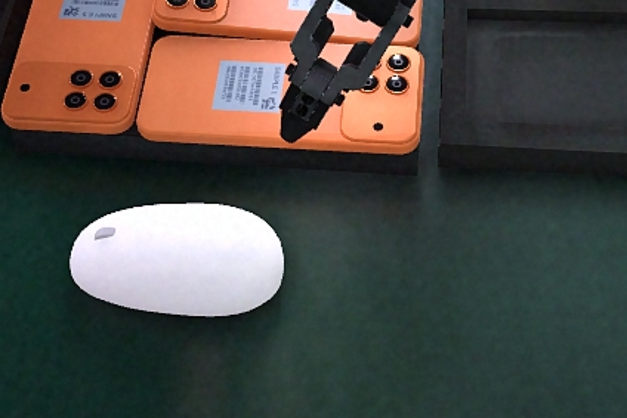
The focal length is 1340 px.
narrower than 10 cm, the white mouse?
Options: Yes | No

Yes

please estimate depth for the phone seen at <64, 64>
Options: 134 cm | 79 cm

79 cm

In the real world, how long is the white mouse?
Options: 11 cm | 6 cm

11 cm

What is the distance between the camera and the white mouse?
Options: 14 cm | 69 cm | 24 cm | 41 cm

69 cm

